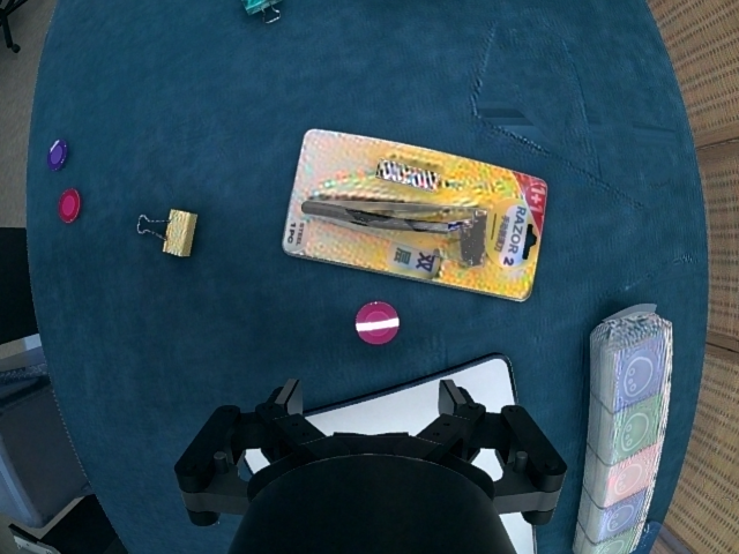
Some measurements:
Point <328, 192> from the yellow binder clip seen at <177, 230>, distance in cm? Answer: 11.4
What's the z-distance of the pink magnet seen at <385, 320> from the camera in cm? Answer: 24.2
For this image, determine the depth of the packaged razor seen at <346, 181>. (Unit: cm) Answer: 23.6
